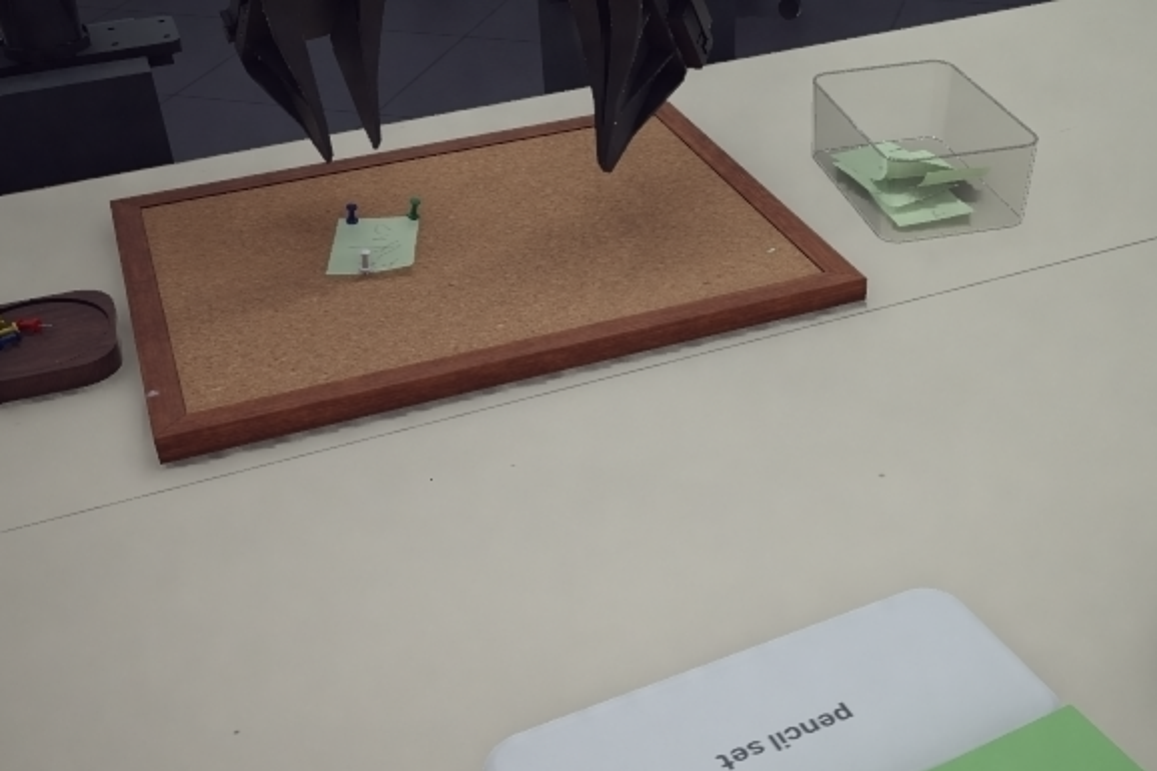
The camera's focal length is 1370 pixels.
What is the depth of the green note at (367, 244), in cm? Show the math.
True span ≈ 5.1 cm
Opposite edges: (332, 246), (415, 243)
Span in the image = √((415 − 332)² + (246 − 243)²) = 83 px
Depth = focal length × true span ÷ span in the image = 1370 × 5.1 ÷ 83 = 84.2 cm
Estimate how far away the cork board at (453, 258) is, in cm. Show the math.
True span ≈ 39.7 cm
Opposite edges: (134, 333), (764, 187)
Span in the image = √((764 − 134)² + (333 − 187)²) = 647 px
Depth = focal length × true span ÷ span in the image = 1370 × 39.7 ÷ 647 = 84.1 cm
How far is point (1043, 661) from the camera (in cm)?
55.3
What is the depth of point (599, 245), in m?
0.83
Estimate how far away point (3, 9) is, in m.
1.04
